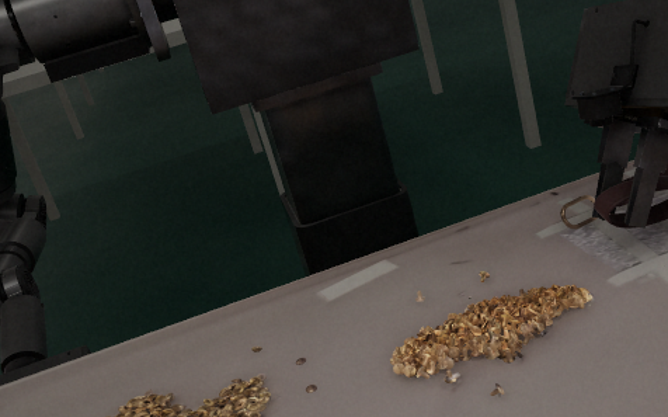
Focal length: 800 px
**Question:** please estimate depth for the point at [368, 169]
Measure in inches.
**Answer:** 41.2

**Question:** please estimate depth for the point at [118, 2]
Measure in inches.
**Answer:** 36.9

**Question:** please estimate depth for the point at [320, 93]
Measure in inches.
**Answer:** 39.4

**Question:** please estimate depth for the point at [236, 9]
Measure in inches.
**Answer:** 36.9

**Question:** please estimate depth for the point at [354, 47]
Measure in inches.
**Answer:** 38.6

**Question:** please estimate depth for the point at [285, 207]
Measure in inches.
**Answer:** 44.6

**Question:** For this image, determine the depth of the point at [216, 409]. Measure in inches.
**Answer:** 22.3

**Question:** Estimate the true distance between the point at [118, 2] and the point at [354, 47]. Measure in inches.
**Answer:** 11.1

